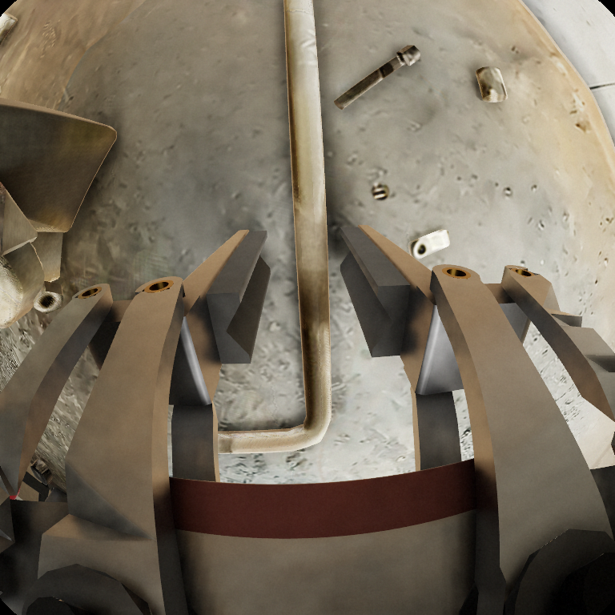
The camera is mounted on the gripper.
measured distance the small dark bolt near <406, 53> to the small silver metal bracket near <434, 245> - 0.09 metres
estimated 3D distance, point <260, 79> to point <400, 301> - 0.12 metres
camera-to-small dark bolt near <406, 53> distance - 0.09 metres
point <400, 301> depth (from camera) - 0.06 metres
the small silver metal bracket near <434, 245> depth estimate - 0.12 metres
point <214, 220> camera distance - 0.12 metres
point <122, 34> distance from viewpoint - 0.09 metres
